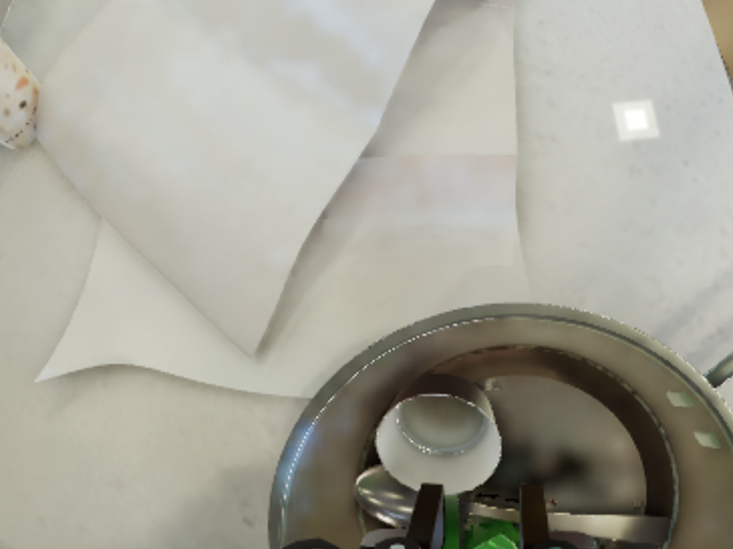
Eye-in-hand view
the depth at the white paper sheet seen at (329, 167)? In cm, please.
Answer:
About 28.1 centimeters from the camera.
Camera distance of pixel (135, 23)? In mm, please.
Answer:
Close to 361 millimeters.
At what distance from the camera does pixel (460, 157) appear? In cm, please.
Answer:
Around 28.5 centimeters.
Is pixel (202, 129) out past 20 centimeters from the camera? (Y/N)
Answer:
Y.
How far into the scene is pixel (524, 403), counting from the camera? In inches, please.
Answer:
10.9 inches, roughly.
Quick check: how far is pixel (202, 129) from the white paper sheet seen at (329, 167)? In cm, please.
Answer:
8.8 centimeters or so.
